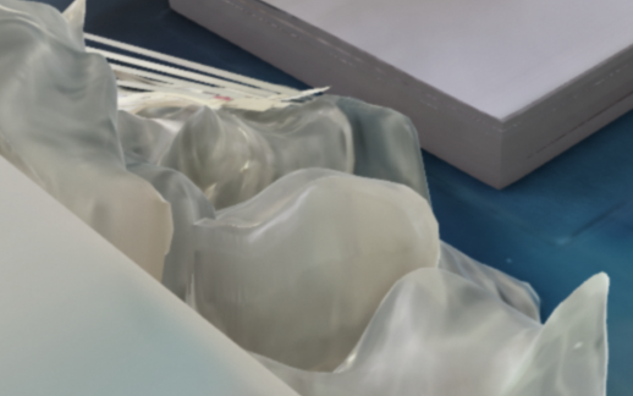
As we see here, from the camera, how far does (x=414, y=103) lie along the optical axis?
34.72 inches

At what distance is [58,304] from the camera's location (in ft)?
1.159

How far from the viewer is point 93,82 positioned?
61.4 centimetres

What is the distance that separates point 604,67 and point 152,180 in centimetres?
48.2

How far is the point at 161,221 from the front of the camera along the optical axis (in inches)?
18.98

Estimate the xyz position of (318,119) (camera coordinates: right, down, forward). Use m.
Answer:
(0.002, -0.064, 0.766)

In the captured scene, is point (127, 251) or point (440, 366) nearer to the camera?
point (440, 366)

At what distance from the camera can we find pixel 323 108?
30.58 inches

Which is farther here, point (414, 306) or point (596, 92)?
point (596, 92)

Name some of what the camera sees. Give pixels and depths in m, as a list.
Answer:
- long thin strip (142, 86): 0.817 m

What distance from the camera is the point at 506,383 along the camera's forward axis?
394mm

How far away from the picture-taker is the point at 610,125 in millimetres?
915

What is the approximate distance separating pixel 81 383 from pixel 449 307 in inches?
7.57

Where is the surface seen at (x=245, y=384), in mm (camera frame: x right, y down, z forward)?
(-24, 62, 314)

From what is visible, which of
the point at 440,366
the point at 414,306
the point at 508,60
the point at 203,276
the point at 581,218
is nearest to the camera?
the point at 440,366

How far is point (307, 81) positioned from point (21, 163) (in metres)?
0.558

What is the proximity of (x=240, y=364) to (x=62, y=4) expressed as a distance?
1.020 meters

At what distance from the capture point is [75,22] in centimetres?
74.5
